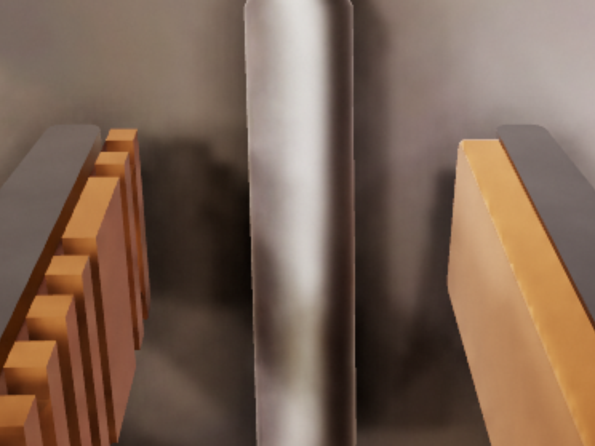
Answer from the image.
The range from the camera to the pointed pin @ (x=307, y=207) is 2.7 inches.
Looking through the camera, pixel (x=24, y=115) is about 3.0 inches away.
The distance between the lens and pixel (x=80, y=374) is 2.0 inches.
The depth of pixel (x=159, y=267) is 3.1 inches.
